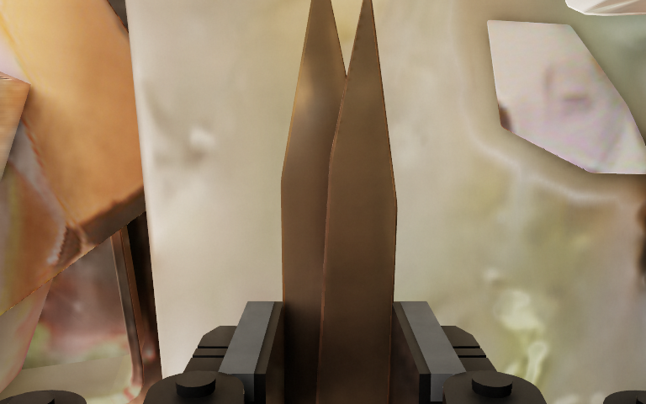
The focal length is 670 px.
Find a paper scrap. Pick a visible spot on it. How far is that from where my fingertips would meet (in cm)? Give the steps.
Where the fingertips would meet: pixel (337, 364), depth ~ 12.2 cm
Paper scrap: pixel (603, 129), depth ~ 28.5 cm
Ahead = object depth - fingertip depth = 28.5 - 12.2 = 16.3 cm
Right of the fingertips ~ 11.8 cm
Down from the fingertips ~ -6.1 cm
Total distance = sqrt(ahead**2 + right**2 + down**2) = sqrt(16.3**2 + 11.8**2 + (-6.1)**2) = 21.0 cm
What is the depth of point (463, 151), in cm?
29.4
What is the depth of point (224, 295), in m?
0.308
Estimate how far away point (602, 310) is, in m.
0.300
